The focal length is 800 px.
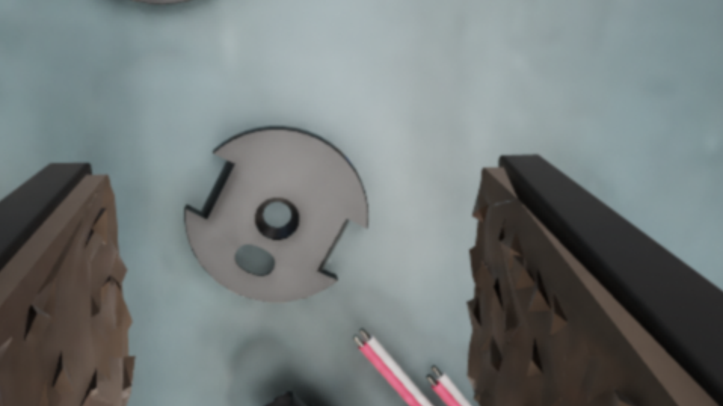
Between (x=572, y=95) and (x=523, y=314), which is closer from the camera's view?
(x=523, y=314)

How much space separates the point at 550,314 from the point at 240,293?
5.8 cm

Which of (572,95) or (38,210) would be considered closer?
(38,210)

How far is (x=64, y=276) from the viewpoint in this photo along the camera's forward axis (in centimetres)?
6.0

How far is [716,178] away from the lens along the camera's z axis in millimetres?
111

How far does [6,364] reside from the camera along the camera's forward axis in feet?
0.16

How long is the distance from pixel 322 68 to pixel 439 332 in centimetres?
4.2

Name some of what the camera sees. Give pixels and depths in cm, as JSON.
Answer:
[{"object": "notched disc", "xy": [326, 215], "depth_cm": 10.6}]

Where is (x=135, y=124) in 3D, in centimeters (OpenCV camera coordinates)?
(-2.9, -1.0, 10.3)

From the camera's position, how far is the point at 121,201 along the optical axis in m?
0.11

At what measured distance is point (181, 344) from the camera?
0.11 m

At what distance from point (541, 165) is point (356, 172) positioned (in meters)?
0.03

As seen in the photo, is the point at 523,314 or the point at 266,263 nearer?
the point at 523,314

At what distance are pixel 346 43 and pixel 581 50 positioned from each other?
0.100 ft

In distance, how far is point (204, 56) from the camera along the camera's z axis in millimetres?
101

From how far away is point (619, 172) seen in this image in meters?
0.11

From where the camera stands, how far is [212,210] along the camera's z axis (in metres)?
0.10

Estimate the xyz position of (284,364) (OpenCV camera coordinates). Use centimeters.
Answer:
(-1.1, 2.4, 11.5)
